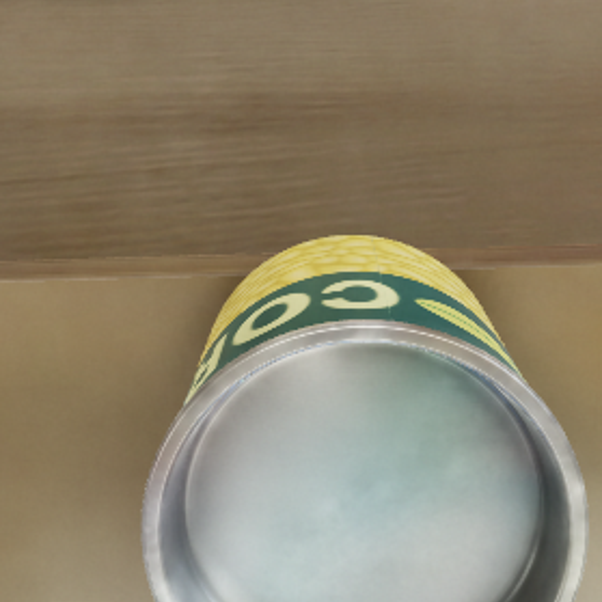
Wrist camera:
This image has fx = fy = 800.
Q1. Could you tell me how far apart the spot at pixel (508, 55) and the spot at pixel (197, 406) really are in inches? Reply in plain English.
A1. Around 8.3 inches.

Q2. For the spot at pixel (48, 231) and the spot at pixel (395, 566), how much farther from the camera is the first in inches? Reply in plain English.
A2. Around 6.6 inches, I think.

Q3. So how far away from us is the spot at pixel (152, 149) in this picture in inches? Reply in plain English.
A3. Its depth is about 11.5 inches.

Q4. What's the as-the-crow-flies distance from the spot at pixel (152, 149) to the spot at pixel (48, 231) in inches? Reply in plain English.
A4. Looks like 2.0 inches.

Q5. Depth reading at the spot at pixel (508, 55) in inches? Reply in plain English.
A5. It's roughly 11.0 inches from the lens.

